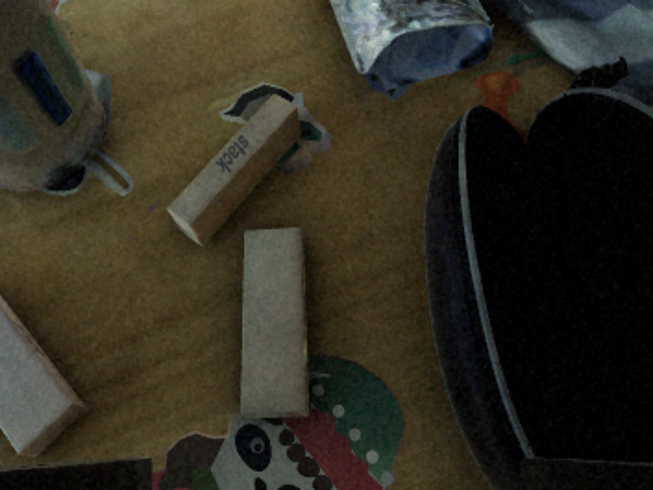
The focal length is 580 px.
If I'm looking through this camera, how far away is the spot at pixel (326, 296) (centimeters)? 25.3 centimeters
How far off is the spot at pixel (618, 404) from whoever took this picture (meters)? 0.230 meters
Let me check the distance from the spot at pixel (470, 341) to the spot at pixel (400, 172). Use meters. 0.112 meters
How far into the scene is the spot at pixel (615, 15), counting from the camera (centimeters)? 28.4 centimeters
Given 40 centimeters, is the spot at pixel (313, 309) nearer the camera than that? Yes
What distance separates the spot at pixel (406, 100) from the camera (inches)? 11.5 inches
